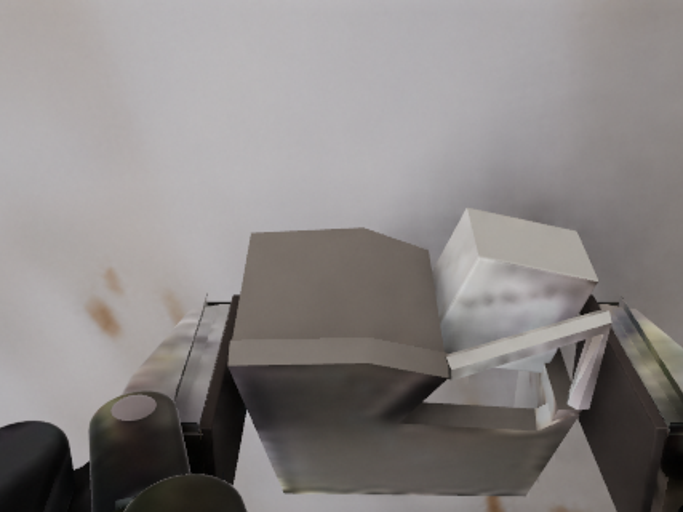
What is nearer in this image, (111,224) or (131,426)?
(131,426)

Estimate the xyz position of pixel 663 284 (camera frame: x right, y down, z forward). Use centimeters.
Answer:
(7.2, 0.6, 19.2)

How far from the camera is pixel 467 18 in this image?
0.160 metres

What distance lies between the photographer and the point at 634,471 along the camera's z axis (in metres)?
0.110

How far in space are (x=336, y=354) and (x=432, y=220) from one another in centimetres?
8.0

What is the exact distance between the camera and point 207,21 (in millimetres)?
161

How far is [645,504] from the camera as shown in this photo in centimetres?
10.7

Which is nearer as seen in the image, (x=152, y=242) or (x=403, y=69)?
(x=403, y=69)

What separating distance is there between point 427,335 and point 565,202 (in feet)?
0.247

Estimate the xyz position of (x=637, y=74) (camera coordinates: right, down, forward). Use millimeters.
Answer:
(57, -35, 166)

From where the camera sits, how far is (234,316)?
0.128 m

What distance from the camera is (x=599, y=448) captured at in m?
0.125

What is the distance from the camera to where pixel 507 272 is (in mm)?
123

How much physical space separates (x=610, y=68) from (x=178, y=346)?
99mm

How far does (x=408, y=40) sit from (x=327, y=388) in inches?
3.01

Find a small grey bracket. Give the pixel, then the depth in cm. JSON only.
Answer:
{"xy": [333, 365], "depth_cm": 10.9}

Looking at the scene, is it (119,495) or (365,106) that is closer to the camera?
(119,495)

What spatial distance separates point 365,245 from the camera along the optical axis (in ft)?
0.433
